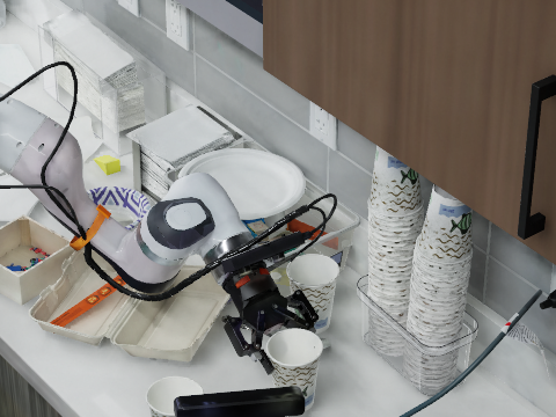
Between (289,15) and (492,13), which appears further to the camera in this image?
(289,15)

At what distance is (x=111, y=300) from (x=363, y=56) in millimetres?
930

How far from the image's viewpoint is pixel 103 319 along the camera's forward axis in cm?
299.5

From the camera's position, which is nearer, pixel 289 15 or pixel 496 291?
pixel 289 15

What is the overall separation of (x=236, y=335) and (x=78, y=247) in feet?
0.993

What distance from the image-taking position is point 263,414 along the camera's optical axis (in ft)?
7.680

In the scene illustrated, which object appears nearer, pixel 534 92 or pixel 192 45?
pixel 534 92

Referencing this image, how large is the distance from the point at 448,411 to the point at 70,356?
0.632 meters

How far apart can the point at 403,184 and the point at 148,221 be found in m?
0.401

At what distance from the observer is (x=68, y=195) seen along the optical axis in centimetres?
277.9

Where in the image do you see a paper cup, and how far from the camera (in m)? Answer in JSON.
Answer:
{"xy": [302, 361], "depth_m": 2.805}

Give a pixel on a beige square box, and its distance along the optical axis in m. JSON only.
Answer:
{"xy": [49, 270], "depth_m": 3.051}

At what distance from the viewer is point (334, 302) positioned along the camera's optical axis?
3038 mm

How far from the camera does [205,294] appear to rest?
9.959 ft

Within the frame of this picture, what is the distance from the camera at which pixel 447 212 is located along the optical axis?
2640 mm

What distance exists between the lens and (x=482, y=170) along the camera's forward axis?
215.6 cm

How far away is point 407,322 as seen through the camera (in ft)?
9.284

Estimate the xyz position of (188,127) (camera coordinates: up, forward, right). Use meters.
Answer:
(0.149, 3.253, -0.166)

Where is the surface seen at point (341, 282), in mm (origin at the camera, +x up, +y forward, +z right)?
(-129, 3086, 110)
